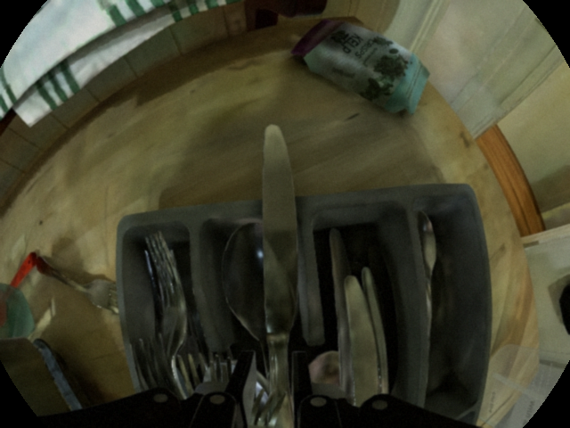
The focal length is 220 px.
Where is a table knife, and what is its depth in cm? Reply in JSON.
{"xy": [273, 209], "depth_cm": 11.2}
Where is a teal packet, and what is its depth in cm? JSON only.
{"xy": [379, 77], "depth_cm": 15.5}
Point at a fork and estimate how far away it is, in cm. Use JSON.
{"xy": [175, 341], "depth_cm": 11.1}
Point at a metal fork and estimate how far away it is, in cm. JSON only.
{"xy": [254, 411], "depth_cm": 9.6}
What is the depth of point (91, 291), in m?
0.136
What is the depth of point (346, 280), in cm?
13.0
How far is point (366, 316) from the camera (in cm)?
12.3
